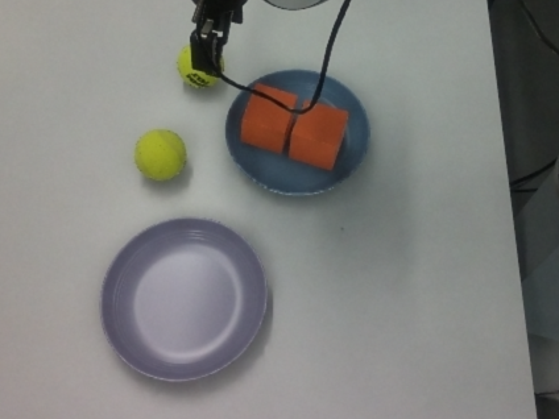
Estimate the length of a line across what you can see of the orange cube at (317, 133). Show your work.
Actual size ≈ 8.4 cm
Opposite edges: (308, 163), (326, 105)
Size in the image = sqrt((326 - 308)^2 + (163 - 105)^2) = 61 px
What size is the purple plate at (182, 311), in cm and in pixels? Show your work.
Actual size ≈ 19.8 cm
Opposite edges: (122, 360), (245, 237)
Size in the image = sqrt((245 - 122)^2 + (360 - 237)^2) = 174 px
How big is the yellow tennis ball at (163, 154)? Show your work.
Actual size ≈ 6.7 cm
Opposite edges: (134, 154), (186, 154)
Size in the image = 186 - 134 = 52 px
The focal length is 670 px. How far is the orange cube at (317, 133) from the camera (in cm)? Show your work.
Depth = focal length * actual size / size in the image = 670 * 8.4 / 61 = 92.3 cm
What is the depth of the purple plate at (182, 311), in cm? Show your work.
Depth = focal length * actual size / size in the image = 670 * 19.8 / 174 = 76.2 cm
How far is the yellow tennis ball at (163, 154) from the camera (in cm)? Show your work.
Depth = focal length * actual size / size in the image = 670 * 6.7 / 52 = 86.3 cm
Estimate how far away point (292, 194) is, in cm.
87.8
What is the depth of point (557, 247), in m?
1.17
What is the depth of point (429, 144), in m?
0.96
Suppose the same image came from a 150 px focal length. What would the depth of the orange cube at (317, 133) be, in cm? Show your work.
Depth = focal length * actual size / size in the image = 150 * 8.4 / 61 = 20.7 cm
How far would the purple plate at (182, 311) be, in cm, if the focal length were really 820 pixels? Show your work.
Depth = focal length * actual size / size in the image = 820 * 19.8 / 174 = 93.3 cm
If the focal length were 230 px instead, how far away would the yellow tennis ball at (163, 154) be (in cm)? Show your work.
Depth = focal length * actual size / size in the image = 230 * 6.7 / 52 = 29.6 cm
